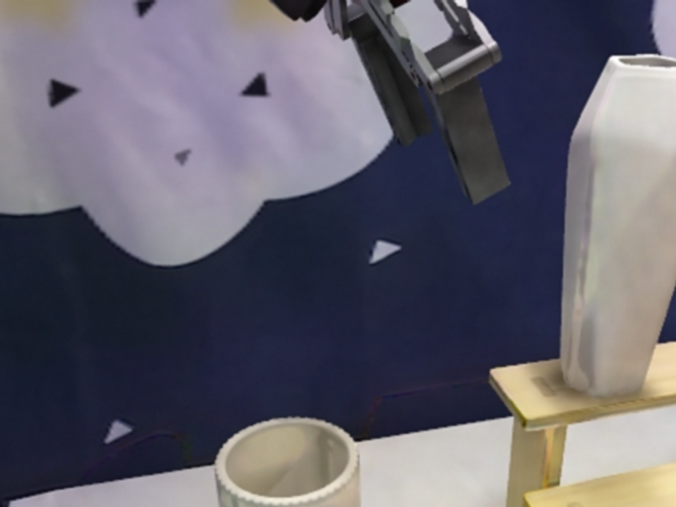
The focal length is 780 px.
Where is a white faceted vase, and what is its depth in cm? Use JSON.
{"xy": [638, 236], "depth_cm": 46.9}
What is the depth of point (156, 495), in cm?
68.8
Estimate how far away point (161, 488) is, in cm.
69.6
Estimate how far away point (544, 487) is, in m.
0.555
